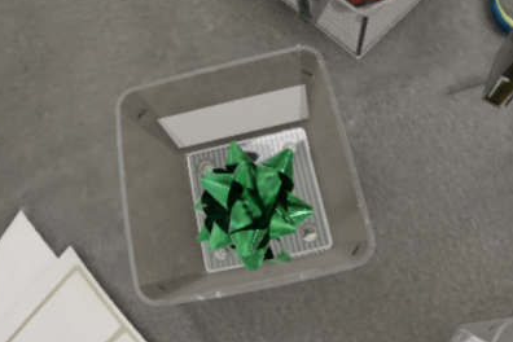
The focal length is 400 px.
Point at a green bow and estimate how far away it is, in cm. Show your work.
Location: (264, 200)
Edges: (240, 260), (266, 159)
Apparent span = √((266 − 240)² + (260 − 159)²) = 104 px
True span ≈ 5.4 cm
Depth = focal length × true span ÷ apparent span = 400 × 5.4 ÷ 104 = 20.8 cm
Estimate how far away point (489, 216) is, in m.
0.219
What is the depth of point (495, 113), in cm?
24.3
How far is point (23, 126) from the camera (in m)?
0.262
